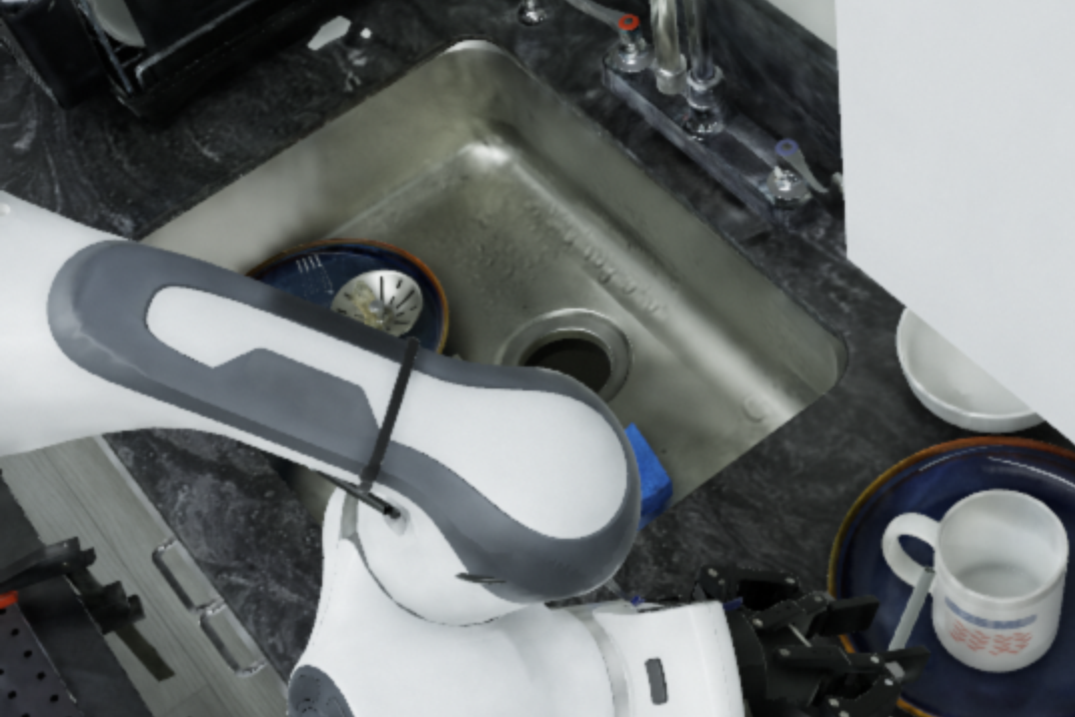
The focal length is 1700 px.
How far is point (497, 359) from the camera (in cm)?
151.0
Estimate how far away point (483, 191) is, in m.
1.618
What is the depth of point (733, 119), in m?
1.394
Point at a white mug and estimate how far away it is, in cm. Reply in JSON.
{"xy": [1019, 607], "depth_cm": 103.1}
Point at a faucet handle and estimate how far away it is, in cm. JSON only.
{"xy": [627, 21], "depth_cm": 141.7}
